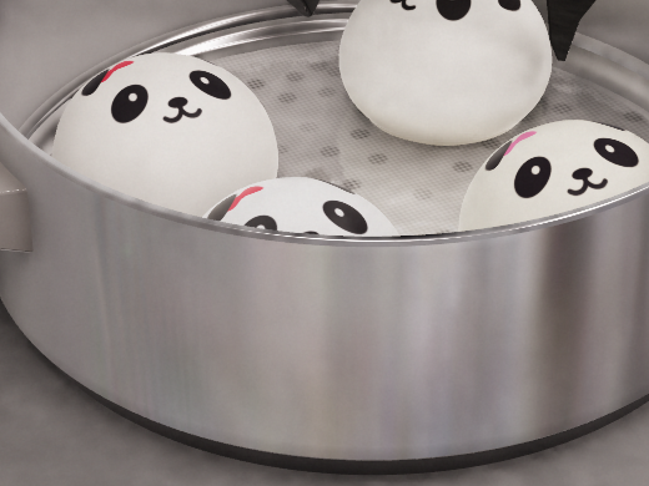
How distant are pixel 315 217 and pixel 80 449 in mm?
92

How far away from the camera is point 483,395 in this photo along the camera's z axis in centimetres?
63.2

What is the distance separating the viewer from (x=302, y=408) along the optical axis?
633 mm

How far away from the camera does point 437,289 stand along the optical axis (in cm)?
60.9

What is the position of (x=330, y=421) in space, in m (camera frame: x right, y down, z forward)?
(0.001, 0.048, 0.634)

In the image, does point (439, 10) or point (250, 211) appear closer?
point (250, 211)

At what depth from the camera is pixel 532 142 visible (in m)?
0.70

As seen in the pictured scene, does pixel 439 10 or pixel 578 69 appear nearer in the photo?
pixel 439 10

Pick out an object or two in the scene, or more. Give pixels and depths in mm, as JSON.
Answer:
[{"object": "white panda bun", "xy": [419, 57], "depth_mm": 757}]

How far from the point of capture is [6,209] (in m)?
0.65

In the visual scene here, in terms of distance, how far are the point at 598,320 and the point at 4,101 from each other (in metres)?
0.22

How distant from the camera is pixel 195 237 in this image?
0.61 meters

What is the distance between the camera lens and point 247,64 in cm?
82.0

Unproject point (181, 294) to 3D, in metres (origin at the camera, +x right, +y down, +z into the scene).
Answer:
(-0.037, 0.014, 0.623)

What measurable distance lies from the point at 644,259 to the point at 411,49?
0.15 meters

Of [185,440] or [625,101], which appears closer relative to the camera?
[185,440]

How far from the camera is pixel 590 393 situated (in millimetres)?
647

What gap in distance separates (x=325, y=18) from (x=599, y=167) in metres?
0.17
